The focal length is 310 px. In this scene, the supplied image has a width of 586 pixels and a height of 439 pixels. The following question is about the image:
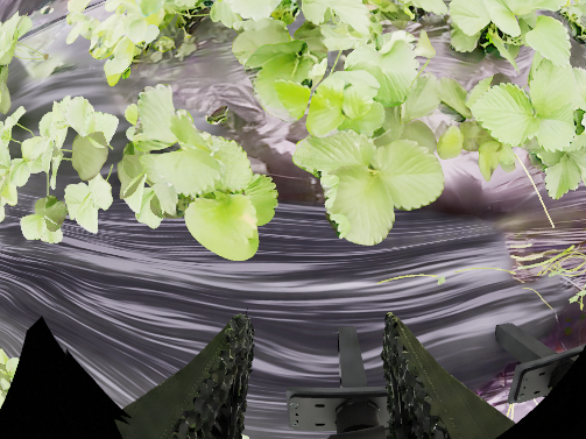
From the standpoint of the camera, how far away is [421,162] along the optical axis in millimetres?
305

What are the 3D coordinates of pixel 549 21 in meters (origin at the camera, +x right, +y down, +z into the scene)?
(0.264, -0.200, 0.193)

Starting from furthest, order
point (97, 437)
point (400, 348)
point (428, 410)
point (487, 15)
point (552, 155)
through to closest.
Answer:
point (552, 155) → point (487, 15) → point (400, 348) → point (428, 410) → point (97, 437)

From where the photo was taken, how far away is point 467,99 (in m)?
0.319

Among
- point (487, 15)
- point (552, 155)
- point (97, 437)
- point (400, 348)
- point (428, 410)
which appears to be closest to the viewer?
point (97, 437)

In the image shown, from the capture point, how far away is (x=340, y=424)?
1.186 ft

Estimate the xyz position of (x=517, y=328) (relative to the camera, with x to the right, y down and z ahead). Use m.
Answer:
(0.502, 0.270, 0.550)

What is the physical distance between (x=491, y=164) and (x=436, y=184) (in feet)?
0.316

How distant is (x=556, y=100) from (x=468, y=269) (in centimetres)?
58.9

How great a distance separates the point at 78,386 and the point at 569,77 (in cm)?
43.0

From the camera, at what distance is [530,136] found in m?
0.275

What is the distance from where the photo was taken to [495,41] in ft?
0.888

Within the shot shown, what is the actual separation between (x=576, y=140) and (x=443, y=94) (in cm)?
22.1

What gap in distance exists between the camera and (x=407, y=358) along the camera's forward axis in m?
0.075

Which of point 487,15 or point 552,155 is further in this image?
point 552,155

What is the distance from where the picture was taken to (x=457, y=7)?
9.67 inches

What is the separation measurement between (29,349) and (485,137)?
42.0 cm

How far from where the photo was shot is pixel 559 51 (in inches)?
7.81

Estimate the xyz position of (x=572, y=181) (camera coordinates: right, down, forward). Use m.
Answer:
(0.416, -0.045, 0.327)

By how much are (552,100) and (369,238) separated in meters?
0.275

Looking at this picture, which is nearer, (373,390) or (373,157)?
(373,157)

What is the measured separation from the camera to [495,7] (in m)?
0.240

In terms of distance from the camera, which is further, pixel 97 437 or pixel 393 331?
pixel 393 331
